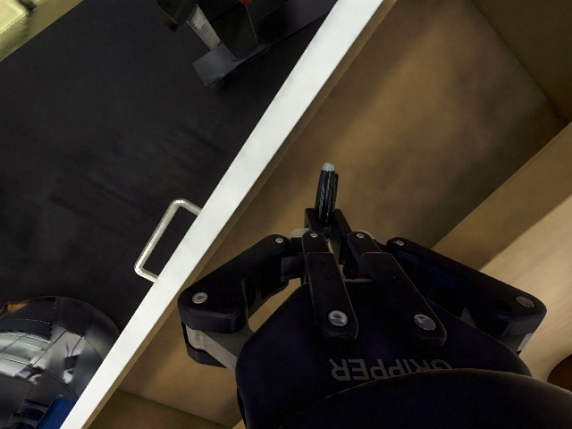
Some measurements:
Prompt: Which is nearer in depth, the surface at x=466, y=260 or the surface at x=65, y=166?
Response: the surface at x=466, y=260

Prompt: Would you say the surface at x=114, y=69 sits under 65 centimeters away from the camera? Answer yes or no.
Response: no

Prompt: Depth reading at the surface at x=517, y=113? No need to be exact.
Response: around 26 centimeters

